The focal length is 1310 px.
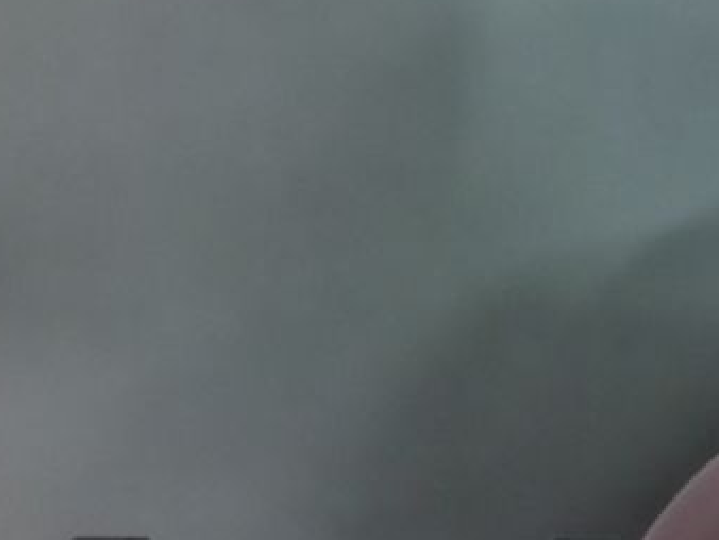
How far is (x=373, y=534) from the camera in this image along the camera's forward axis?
24.4cm

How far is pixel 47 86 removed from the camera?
0.750 ft

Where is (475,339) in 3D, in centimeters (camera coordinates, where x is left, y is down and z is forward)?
(-2.2, 1.3, 24.6)

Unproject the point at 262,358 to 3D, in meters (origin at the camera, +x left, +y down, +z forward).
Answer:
(0.017, 0.016, 0.238)

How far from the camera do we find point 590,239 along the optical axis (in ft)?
0.818

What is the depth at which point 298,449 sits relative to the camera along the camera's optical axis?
0.240 meters

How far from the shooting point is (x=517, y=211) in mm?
246

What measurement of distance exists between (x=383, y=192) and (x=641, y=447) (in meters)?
0.072

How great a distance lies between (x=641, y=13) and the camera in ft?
0.817

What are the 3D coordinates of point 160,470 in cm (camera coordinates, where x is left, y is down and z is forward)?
(3.5, 3.6, 23.6)

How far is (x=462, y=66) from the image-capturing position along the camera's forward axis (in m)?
0.243

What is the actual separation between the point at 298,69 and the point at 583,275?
2.63 inches

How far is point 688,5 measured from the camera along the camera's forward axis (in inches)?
9.87

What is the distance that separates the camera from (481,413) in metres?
0.247
